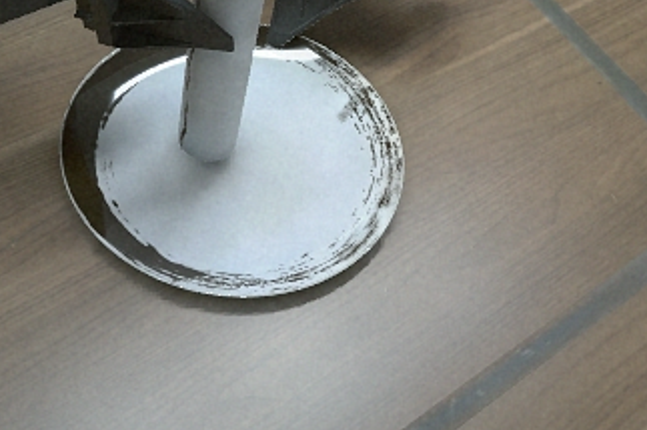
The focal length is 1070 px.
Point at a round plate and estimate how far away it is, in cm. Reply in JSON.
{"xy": [305, 229], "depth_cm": 81.7}
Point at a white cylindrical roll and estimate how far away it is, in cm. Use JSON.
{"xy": [221, 91], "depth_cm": 75.5}
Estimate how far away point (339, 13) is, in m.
0.95
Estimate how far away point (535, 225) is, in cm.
87.0
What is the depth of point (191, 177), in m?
0.82
